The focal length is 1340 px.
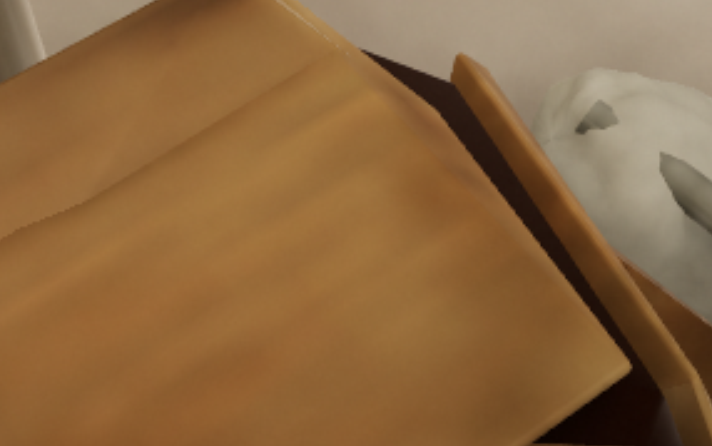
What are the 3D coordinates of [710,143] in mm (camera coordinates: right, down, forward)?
(28, -6, 106)

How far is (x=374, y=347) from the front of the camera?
2.68 inches

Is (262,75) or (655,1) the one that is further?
(655,1)

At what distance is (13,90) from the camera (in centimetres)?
7.4

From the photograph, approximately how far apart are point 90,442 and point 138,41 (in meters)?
0.024

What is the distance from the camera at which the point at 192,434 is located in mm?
65

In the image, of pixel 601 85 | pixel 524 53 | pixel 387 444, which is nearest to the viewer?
pixel 387 444

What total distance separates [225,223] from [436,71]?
0.223 ft

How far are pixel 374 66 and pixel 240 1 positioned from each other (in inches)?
0.39

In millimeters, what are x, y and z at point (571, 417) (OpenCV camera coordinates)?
(11, 10, 68)

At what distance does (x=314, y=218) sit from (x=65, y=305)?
14 millimetres

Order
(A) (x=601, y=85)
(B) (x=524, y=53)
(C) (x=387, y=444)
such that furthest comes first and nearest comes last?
(B) (x=524, y=53) > (A) (x=601, y=85) > (C) (x=387, y=444)

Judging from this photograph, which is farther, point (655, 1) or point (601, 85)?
point (655, 1)

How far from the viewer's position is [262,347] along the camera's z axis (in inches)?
2.68

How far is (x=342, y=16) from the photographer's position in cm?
14.0

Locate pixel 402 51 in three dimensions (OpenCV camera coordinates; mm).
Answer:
(5, -18, 138)

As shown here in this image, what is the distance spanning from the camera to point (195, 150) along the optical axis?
0.076 meters

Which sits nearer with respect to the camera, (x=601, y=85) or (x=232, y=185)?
(x=232, y=185)

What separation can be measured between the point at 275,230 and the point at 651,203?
1.58 inches

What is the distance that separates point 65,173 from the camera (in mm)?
74

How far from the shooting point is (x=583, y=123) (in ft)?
0.343

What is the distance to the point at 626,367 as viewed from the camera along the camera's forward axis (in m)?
0.068
